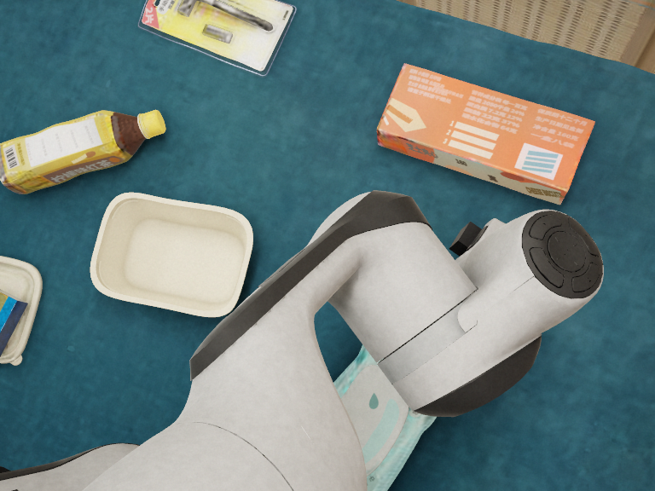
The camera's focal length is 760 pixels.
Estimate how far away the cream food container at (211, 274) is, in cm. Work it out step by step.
True span ≈ 18.7 cm
Edge pixels: (97, 238), (247, 269)
Span in pixels = √((247 - 97)² + (269 - 238)²) = 153 px
Depth = focal length · true span / span in pixels = 760 · 18.7 / 153 = 92.9 cm
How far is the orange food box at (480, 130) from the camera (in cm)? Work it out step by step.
True span ≈ 22.6 cm
Edge pixels: (388, 100), (578, 163)
Span in pixels = √((578 - 388)² + (163 - 100)²) = 200 px
Depth = focal length · true span / span in pixels = 760 · 22.6 / 200 = 85.9 cm
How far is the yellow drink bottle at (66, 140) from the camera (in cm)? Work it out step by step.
True span ≈ 6.9 cm
Edge pixels: (60, 122), (78, 175)
Span in pixels = √((78 - 60)² + (175 - 122)²) = 56 px
Depth = focal length · true span / span in pixels = 760 · 6.9 / 56 = 93.6 cm
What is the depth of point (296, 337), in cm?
41.9
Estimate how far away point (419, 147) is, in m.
0.880
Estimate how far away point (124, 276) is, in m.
0.930
